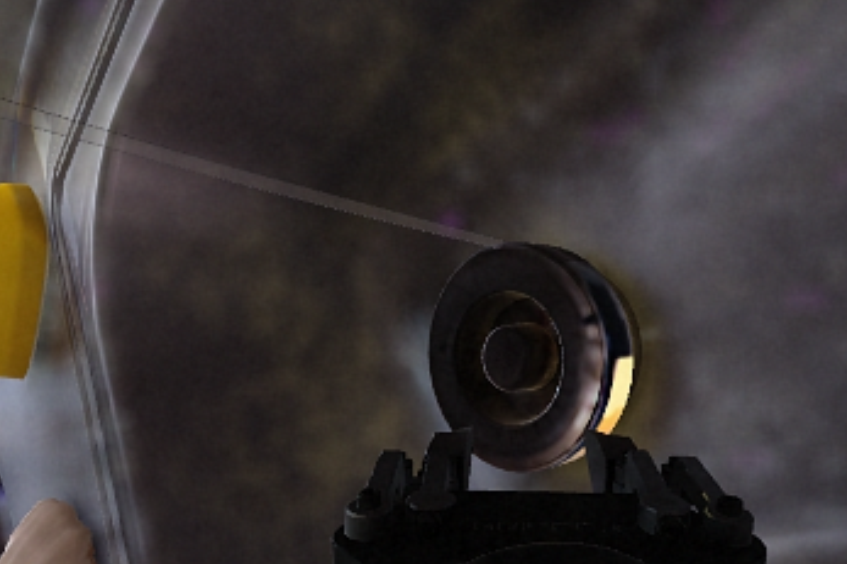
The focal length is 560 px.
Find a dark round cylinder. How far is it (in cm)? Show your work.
Location: (535, 372)
Edges: (529, 244), (529, 470)
Apparent size = 470 - 244 = 226 px
Physical size ≈ 13.5 cm
Depth = focal length × physical size / apparent size = 560 × 13.5 / 226 = 33.5 cm
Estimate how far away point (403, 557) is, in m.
0.110
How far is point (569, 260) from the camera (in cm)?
32.4
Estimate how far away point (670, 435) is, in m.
0.319
